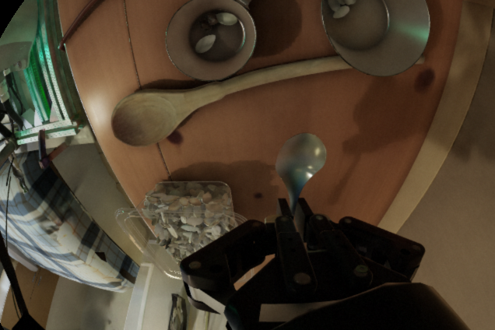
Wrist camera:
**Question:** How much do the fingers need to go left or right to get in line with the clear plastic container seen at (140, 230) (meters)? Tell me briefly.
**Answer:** Should be 0.16 metres left.

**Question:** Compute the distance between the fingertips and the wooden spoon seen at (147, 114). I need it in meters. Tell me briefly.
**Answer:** About 0.16 metres from the wooden spoon seen at (147, 114).

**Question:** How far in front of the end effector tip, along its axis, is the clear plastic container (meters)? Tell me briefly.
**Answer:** About 0.03 metres, forward only.

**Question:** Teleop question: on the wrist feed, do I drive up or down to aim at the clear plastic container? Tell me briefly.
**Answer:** Should be down.

